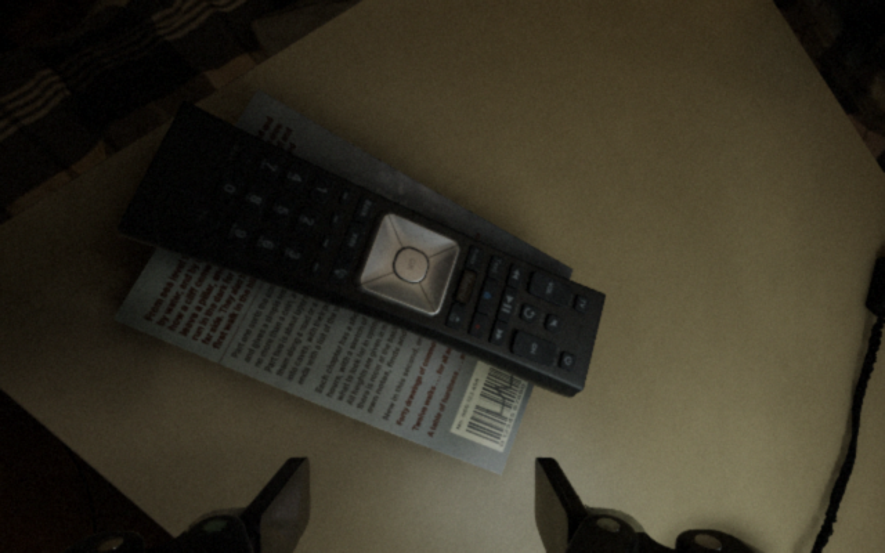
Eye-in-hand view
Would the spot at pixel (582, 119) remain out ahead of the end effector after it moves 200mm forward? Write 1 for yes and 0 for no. 0
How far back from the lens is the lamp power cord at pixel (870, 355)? 341mm
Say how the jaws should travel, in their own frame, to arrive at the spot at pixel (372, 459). 27mm left, then 21mm down, then 61mm forward
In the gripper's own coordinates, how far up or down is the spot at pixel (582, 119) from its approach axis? 168mm up
